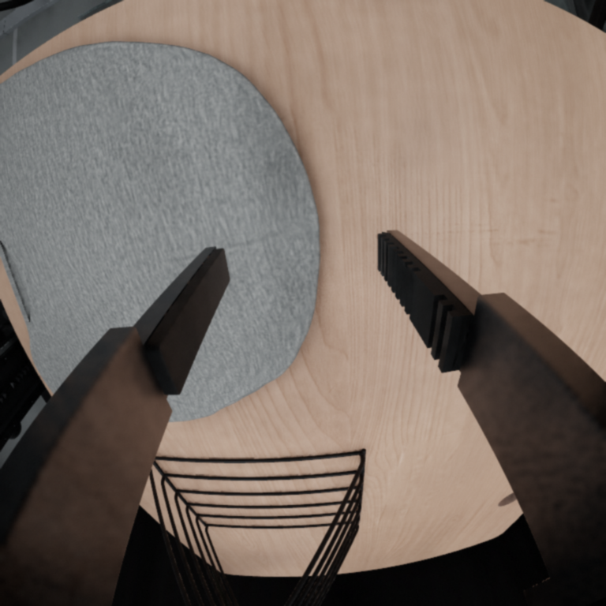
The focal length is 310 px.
What's the straight distance from the black wire rack at column 350, row 536 over to pixel column 545, row 200?
13.4 inches.
What's the straight distance from pixel column 248, row 238 over to pixel column 375, row 177?
2.6 inches.
What's the straight distance from pixel column 280, row 604 over to pixel column 443, row 120?
67.3 inches.
What's the straight distance from pixel column 454, row 41 over to pixel column 200, row 222?
6.2 inches.
Is the black wire rack at column 350, row 536 nearer than 8 inches to the camera or not?
No.
